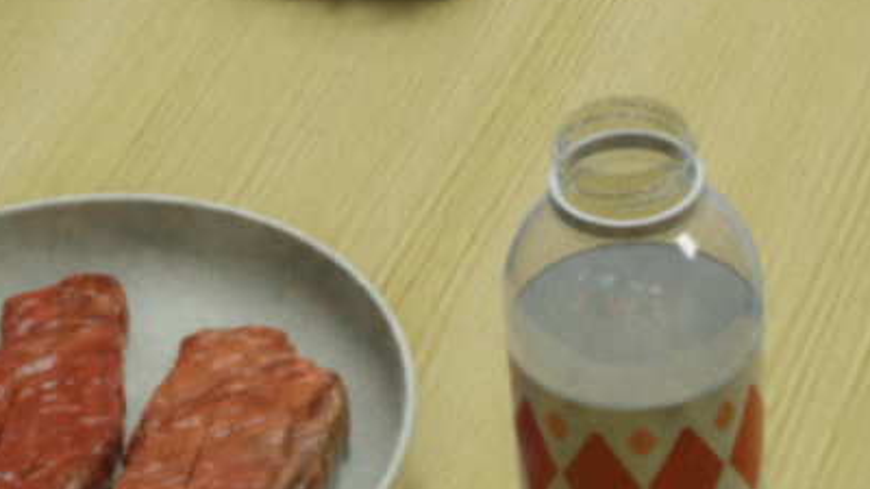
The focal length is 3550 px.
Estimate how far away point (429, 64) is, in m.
1.23
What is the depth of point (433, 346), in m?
1.11
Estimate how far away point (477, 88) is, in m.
1.21
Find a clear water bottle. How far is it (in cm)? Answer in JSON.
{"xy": [599, 314], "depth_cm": 87.0}
